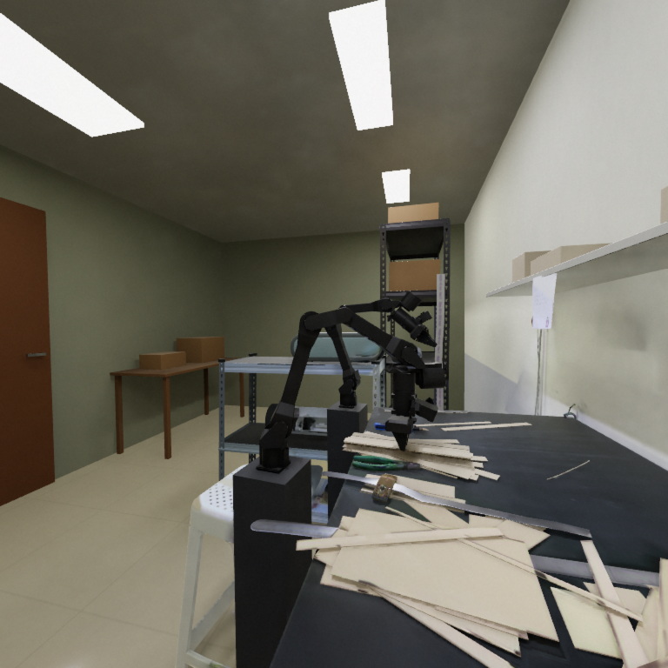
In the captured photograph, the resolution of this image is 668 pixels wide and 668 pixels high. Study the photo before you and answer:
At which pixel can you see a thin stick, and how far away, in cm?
[601,600], 37.6 cm

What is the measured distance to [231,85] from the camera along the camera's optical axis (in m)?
1.612

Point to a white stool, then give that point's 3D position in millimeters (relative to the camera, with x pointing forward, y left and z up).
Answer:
(215, 519), at (939, 359, -561)

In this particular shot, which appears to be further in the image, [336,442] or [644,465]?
[336,442]

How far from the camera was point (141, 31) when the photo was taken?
4.309 ft

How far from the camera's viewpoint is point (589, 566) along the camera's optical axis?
444 mm

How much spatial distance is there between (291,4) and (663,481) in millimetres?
1910

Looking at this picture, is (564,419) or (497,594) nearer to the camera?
(497,594)

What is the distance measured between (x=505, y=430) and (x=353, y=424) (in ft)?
1.796

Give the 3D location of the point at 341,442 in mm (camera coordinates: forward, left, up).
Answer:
(1290, -31, -450)

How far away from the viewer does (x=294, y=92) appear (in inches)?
65.53

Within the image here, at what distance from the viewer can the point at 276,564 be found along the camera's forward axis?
0.701 meters

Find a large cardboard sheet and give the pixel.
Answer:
(419, 564)

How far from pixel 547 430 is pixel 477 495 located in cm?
55.1

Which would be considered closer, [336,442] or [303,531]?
[303,531]

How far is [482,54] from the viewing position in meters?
1.439

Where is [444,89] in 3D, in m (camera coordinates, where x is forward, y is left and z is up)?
(1.650, -0.585, 1.301)

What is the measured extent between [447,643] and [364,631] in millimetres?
91

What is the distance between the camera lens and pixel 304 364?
0.761 meters

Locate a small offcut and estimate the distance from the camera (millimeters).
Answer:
(521, 533), 508 millimeters

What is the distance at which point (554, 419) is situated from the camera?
1.129m
